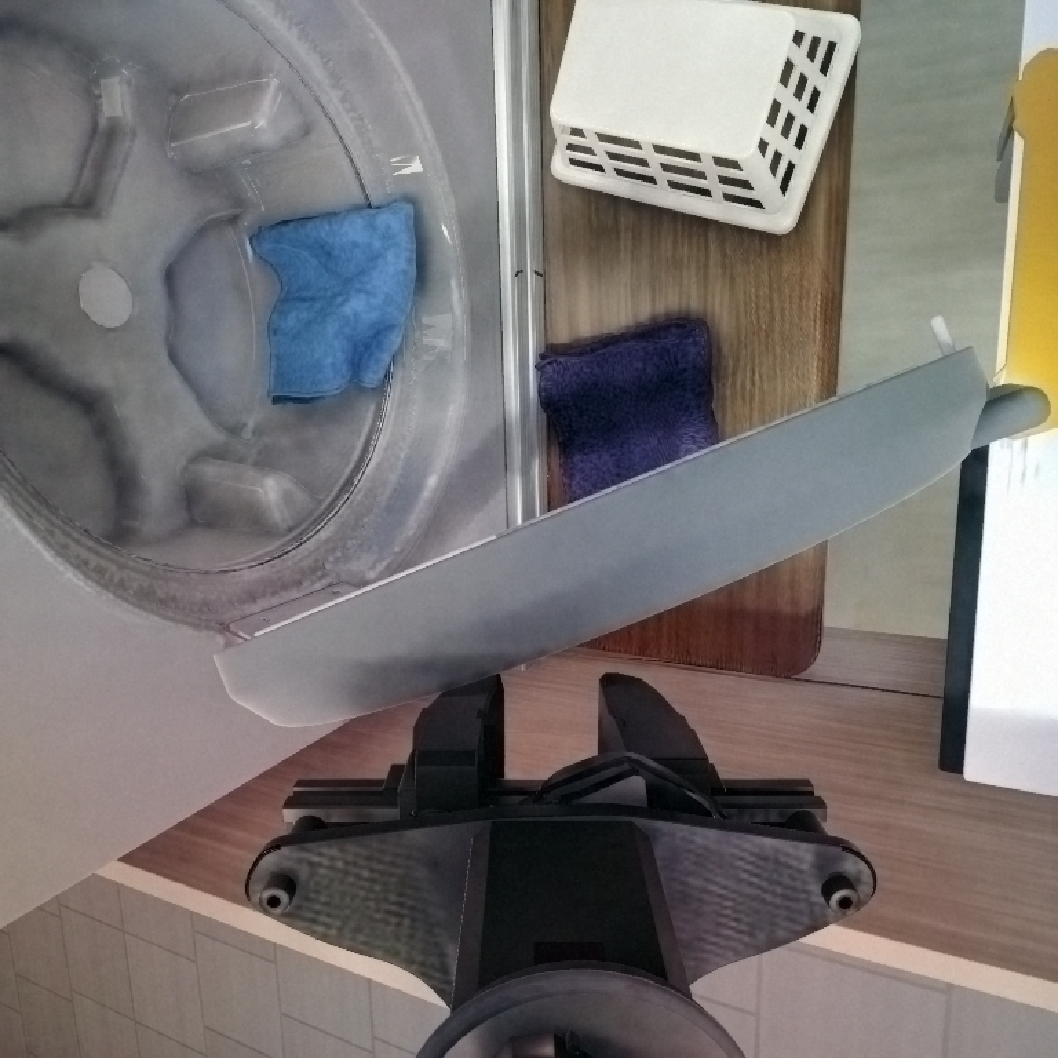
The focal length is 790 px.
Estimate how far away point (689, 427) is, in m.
0.450
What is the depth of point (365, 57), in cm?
35.4
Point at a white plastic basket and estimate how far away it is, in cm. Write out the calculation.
Pixel: (703, 55)
Edge pixels: (562, 63), (830, 129)
Apparent size = sqrt((830 - 562)^2 + (129 - 63)^2) = 276 px
Actual size: about 13.8 cm
Depth = focal length * actual size / apparent size = 790 * 13.8 / 276 = 39.5 cm
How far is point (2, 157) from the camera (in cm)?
32.6
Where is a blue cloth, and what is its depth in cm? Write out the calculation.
Pixel: (349, 325)
Edge pixels: (330, 214), (349, 382)
Apparent size = sqrt((349 - 330)^2 + (382 - 214)^2) = 169 px
Actual size: about 8.5 cm
Depth = focal length * actual size / apparent size = 790 * 8.5 / 169 = 39.7 cm
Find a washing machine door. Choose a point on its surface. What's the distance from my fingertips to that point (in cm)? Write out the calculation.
Where the fingertips would meet: pixel (551, 708), depth: about 19.1 cm
Washing machine door: pixel (475, 634), depth: about 15.2 cm
Forward = object depth - fingertip depth = 15.2 - 19.1 = -3.9 cm
Right of the fingertips: about -1.6 cm
Down from the fingertips: about -2.3 cm
Total distance = sqrt(forward^2 + right^2 + down^2) = sqrt((-3.9)^2 + (-1.6)^2 + (-2.3)^2) = 4.8 cm
